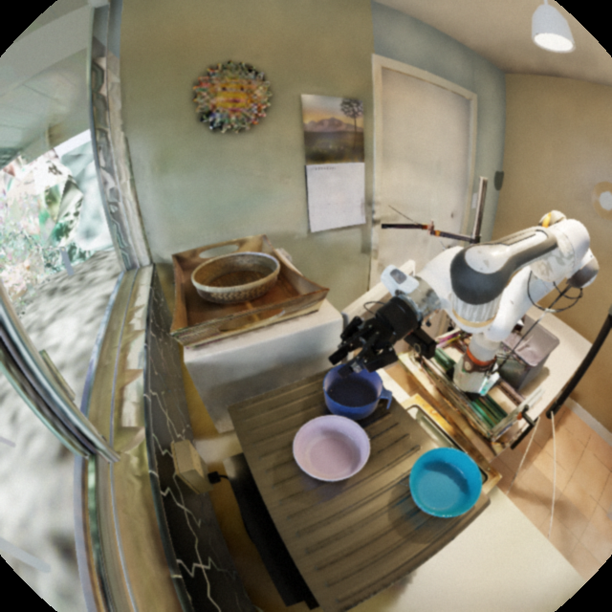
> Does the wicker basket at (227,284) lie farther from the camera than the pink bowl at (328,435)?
yes
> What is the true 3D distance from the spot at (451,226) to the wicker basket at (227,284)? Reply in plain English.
Taking depth into account, the spot at (451,226) and the wicker basket at (227,284) are 159.7 centimeters apart.
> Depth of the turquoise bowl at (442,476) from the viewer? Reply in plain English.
From the viewpoint of this photo, the turquoise bowl at (442,476) is 33.0 centimeters away.
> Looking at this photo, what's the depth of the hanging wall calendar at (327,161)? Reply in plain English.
The camera depth at the hanging wall calendar at (327,161) is 104.7 centimeters.
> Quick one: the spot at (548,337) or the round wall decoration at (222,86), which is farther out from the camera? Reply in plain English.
Of the round wall decoration at (222,86) and the spot at (548,337), the one sitting further away is the spot at (548,337).
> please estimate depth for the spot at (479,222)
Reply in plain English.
In camera coordinates, the spot at (479,222) has a depth of 96.7 centimeters.
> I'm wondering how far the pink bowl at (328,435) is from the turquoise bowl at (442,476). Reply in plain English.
The distance from the turquoise bowl at (442,476) to the pink bowl at (328,435) is 20.4 centimeters.
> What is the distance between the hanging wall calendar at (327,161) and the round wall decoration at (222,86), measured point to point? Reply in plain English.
distance from the hanging wall calendar at (327,161) to the round wall decoration at (222,86) is roughly 53.8 centimeters
